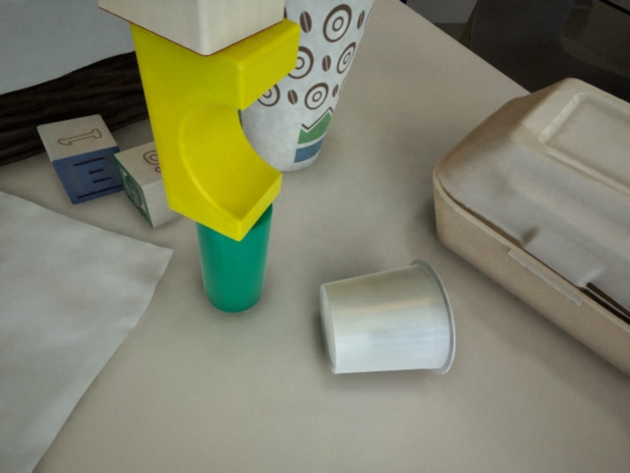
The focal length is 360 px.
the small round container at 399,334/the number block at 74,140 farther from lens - The number block
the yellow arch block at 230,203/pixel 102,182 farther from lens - Pixel 102,182
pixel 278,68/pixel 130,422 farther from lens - Pixel 130,422
